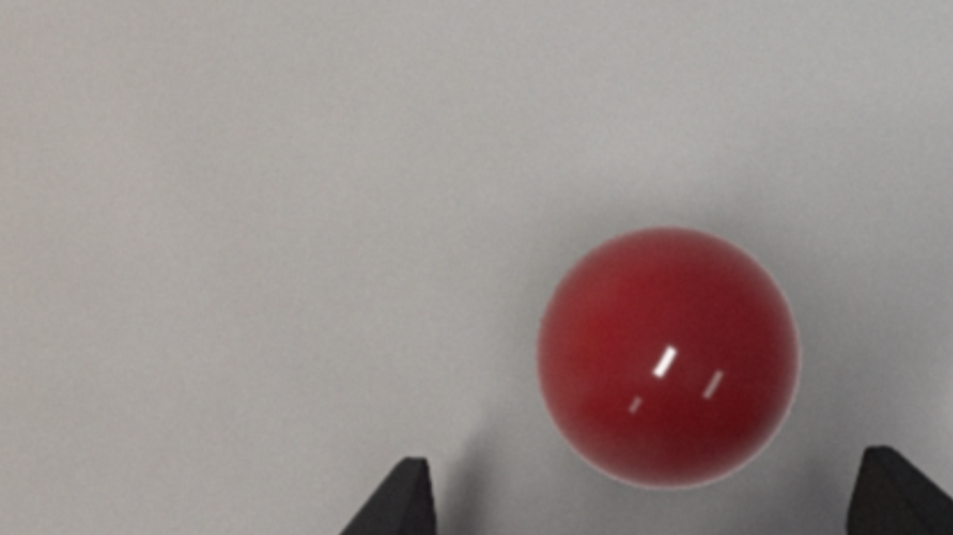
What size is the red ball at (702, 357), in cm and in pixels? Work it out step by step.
True span ≈ 3.3 cm
Opposite edges: (535, 357), (801, 357)
Span in the image = 801 − 535 = 266 px
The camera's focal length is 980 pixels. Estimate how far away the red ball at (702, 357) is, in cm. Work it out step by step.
Distance = focal length × true span ÷ span in the image = 980 × 3.3 ÷ 266 = 12.2 cm
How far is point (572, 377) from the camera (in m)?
0.120
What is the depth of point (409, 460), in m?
0.115
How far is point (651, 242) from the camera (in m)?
0.122
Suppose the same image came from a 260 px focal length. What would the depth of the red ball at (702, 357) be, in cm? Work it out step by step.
Distance = focal length × true span ÷ span in the image = 260 × 3.3 ÷ 266 = 3.2 cm
